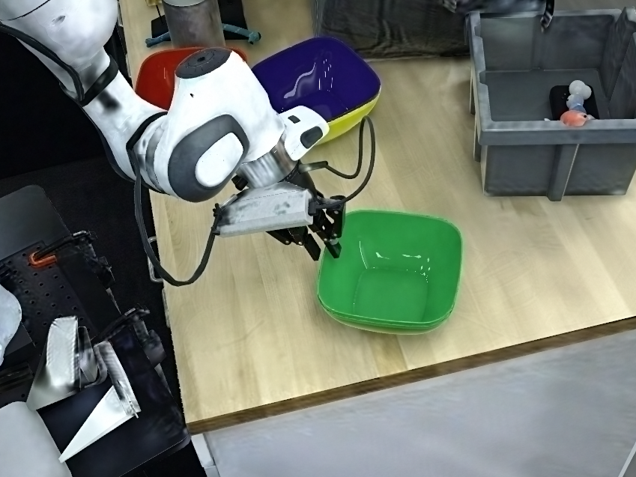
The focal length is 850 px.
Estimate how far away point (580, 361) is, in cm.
134.9
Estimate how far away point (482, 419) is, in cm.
143.2
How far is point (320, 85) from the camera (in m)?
1.55
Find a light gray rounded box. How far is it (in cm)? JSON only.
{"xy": [20, 432], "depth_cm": 111.8}
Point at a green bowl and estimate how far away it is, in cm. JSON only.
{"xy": [384, 283], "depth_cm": 127.7}
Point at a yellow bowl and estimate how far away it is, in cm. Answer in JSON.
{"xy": [345, 124], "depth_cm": 143.5}
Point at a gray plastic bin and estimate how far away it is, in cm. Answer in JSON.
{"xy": [506, 79], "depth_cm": 153.9}
